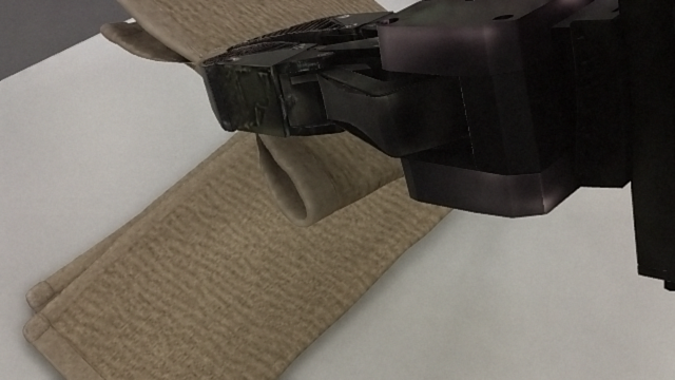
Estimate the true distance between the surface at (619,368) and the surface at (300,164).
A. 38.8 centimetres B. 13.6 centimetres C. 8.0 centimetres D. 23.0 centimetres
A

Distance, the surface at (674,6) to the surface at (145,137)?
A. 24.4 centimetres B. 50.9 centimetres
B

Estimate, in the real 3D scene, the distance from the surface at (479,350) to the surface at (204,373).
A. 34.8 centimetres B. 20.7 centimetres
B

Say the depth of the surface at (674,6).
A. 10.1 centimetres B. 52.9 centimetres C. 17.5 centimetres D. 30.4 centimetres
C

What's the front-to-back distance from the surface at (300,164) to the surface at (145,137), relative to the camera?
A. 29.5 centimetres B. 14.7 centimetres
A

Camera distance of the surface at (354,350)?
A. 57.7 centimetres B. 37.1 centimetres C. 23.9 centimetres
A

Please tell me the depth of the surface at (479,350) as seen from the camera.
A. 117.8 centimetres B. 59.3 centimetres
B

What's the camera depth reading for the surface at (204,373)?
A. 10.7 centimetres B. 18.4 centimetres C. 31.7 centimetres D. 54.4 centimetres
D

